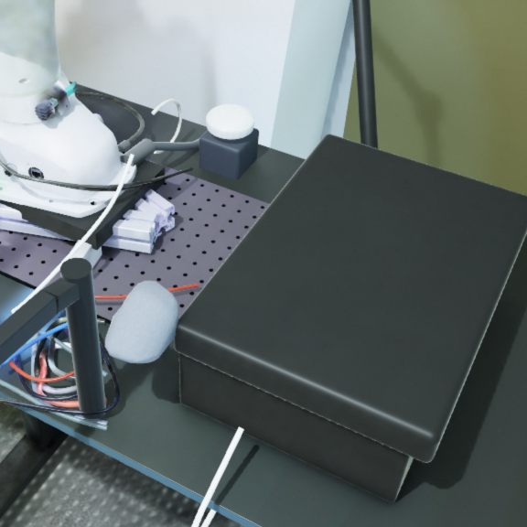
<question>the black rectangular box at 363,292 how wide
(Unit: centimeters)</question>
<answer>It measures about 28.3 cm.</answer>
